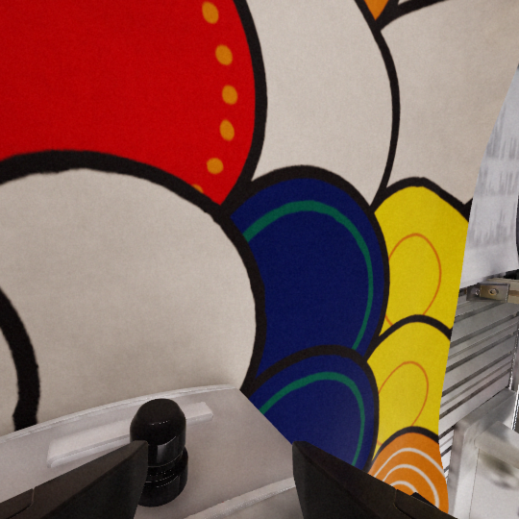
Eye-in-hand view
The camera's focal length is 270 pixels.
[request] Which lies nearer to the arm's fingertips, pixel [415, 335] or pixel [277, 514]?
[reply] Pixel [277, 514]
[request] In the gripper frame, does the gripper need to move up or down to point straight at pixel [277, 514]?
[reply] Down
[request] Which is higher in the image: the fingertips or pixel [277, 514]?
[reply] The fingertips
